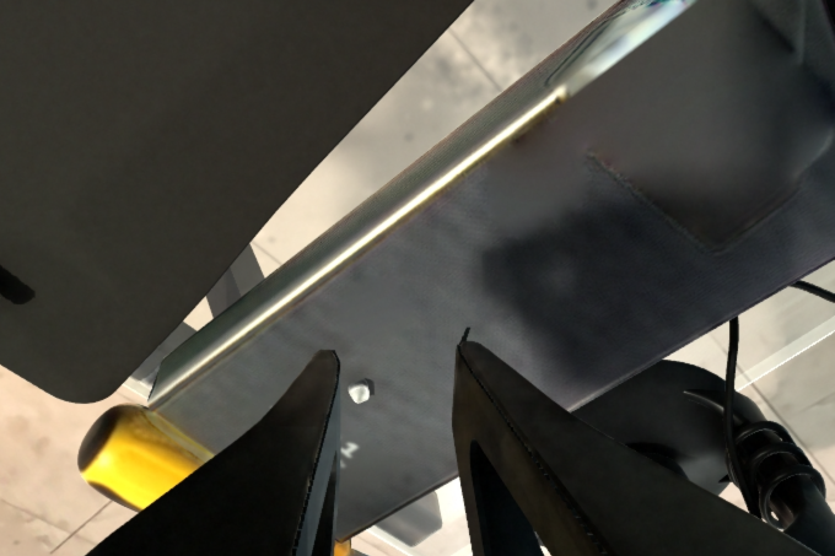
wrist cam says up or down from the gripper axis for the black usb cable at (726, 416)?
Down.
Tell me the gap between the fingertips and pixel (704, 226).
10.7 centimetres.
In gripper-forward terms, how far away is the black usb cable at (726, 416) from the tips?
7.0 centimetres.
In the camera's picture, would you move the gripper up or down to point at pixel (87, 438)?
Down.
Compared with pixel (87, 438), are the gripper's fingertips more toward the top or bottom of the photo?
Top.
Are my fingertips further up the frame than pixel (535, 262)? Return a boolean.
False.
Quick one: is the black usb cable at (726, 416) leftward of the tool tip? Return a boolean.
False
